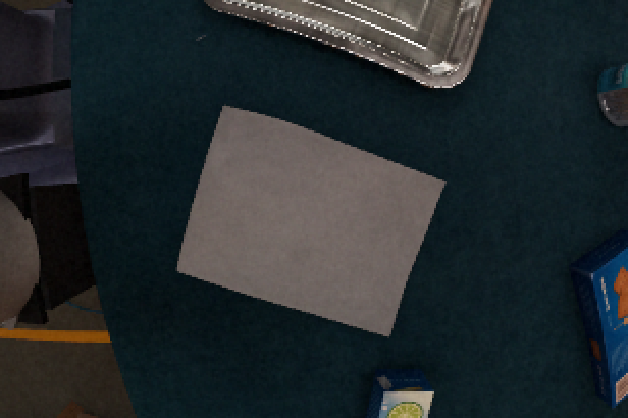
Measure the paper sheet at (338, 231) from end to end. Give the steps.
Physical size ≈ 20.9 cm
Opposite edges: (198, 185), (415, 257)
Size in the image = sqrt((415 - 198)^2 + (257 - 185)^2) = 229 px
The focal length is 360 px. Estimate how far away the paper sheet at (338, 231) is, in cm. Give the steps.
Distance = focal length * physical size / size in the image = 360 * 20.9 / 229 = 32.9 cm
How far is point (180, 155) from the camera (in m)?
0.307
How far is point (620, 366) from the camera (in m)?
0.318
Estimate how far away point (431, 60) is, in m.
0.289
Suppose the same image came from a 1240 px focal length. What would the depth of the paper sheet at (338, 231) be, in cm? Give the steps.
Distance = focal length * physical size / size in the image = 1240 * 20.9 / 229 = 113.2 cm
